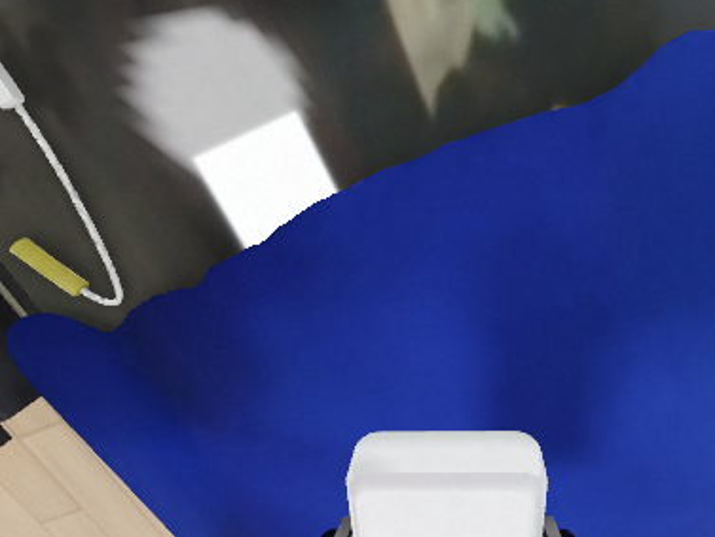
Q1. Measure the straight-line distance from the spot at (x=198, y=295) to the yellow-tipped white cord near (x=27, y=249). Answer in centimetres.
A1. 10.6 centimetres

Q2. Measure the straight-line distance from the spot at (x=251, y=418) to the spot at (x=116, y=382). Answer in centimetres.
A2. 9.7 centimetres

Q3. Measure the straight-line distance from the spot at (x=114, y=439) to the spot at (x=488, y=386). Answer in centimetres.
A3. 28.7 centimetres

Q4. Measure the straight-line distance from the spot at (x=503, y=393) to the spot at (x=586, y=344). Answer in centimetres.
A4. 6.9 centimetres

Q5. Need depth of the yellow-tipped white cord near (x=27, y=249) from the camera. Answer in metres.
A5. 0.353 metres

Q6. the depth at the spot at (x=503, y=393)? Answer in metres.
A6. 0.324 metres

